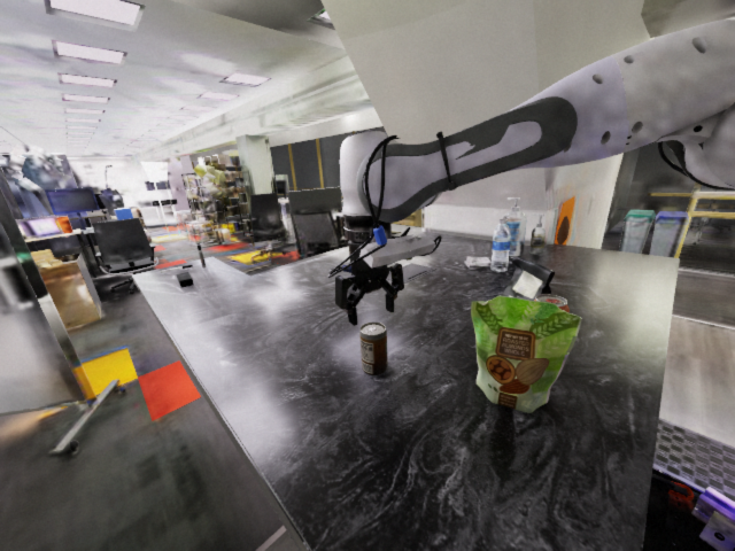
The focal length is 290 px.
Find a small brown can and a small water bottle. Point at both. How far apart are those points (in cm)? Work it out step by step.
Small brown can: at (376, 356), depth ≈ 61.4 cm
Small water bottle: at (501, 246), depth ≈ 114.8 cm
Difference in the image plane ≈ 57.8 cm
Depth difference = 114.8 - 61.4 = 53.4 cm
Total distance = √(difference in the image plane² + depth difference²) = √(57.8² + 53.4²) = 78.7 cm
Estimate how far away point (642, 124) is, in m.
0.32
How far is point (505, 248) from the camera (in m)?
1.15
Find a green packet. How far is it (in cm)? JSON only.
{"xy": [530, 340], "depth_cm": 50.5}
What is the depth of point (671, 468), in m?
0.64
